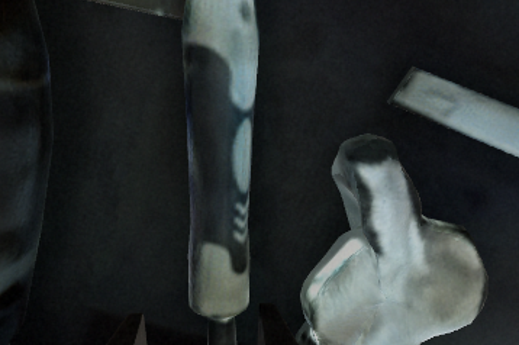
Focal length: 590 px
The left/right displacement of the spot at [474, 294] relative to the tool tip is 6.4 cm to the right.
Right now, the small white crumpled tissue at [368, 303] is 4.0 cm from the gripper tips.
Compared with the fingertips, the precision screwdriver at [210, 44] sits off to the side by 0.2 cm to the right.
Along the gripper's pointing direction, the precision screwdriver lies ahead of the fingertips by 3.6 cm.
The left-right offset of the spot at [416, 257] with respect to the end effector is 5.0 cm to the right.
